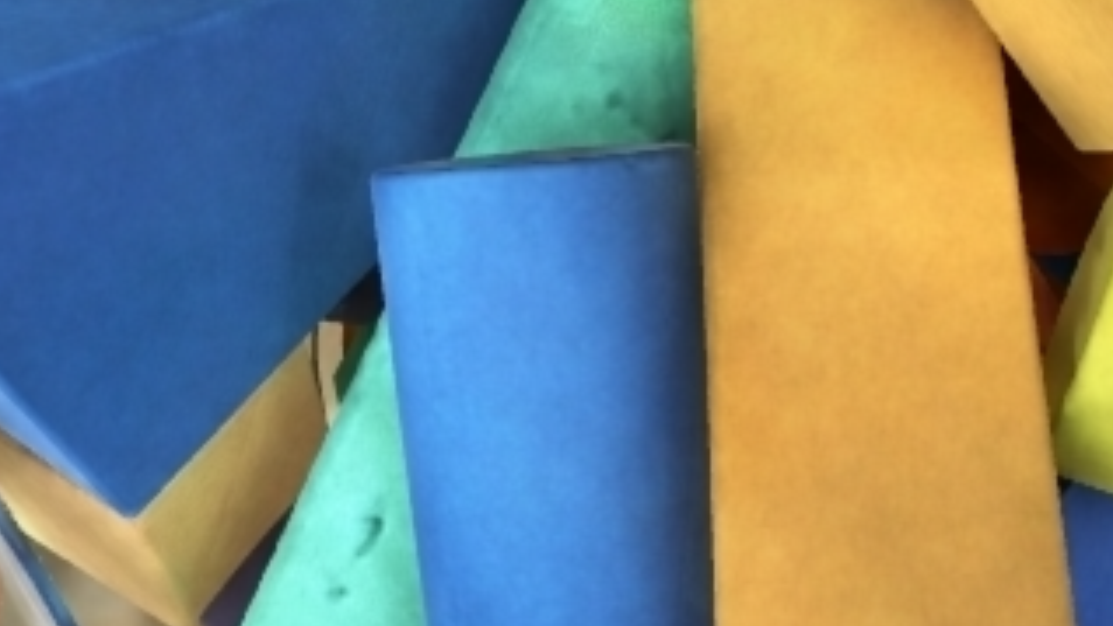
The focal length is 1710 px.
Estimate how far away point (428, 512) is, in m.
0.200
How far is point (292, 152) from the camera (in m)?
0.221
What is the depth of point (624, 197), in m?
0.188
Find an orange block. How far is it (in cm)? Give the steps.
Location: (852, 337)
Edges: (707, 392), (1042, 373)
Apparent size = sqrt((1042 - 707)**2 + (392 - 373)**2) = 336 px
Actual size ~ 3.7 cm
Distance = focal length * actual size / apparent size = 1710 * 3.7 / 336 = 18.8 cm
